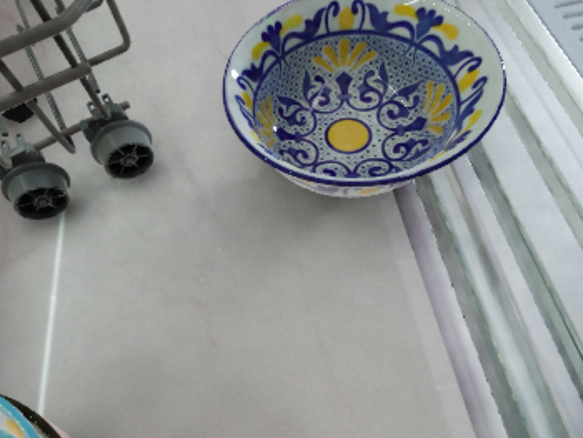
estimated 3D distance, the spot at x=292, y=200 to the spot at x=27, y=170 (millimeters)	143
deeper object, the spot at x=533, y=343 vs the spot at x=72, y=227	spot at x=72, y=227
distance from camera to the spot at x=159, y=340 (millimeters)	180
nearest pick (the spot at x=292, y=200, the spot at x=109, y=423)	spot at x=109, y=423
depth reading for the spot at x=215, y=407 (millimeters)	167
the spot at x=27, y=170 camera depth (millimeters)	186
